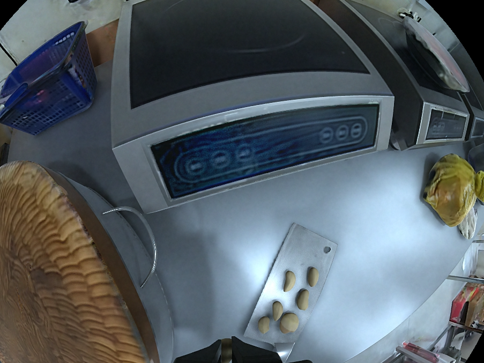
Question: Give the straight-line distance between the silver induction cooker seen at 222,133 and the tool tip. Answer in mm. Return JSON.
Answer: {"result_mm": 187}

